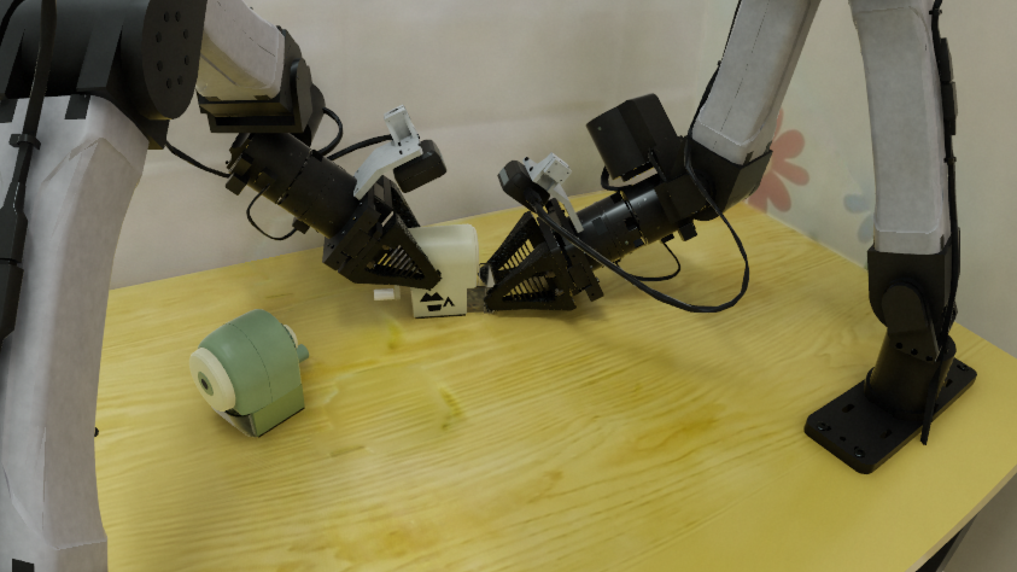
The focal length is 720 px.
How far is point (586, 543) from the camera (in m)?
0.424
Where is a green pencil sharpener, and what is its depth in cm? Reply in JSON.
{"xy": [258, 357], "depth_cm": 48.0}
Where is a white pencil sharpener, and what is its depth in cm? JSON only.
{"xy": [446, 255], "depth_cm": 63.0}
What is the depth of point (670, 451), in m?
0.501
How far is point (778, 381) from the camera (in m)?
0.575
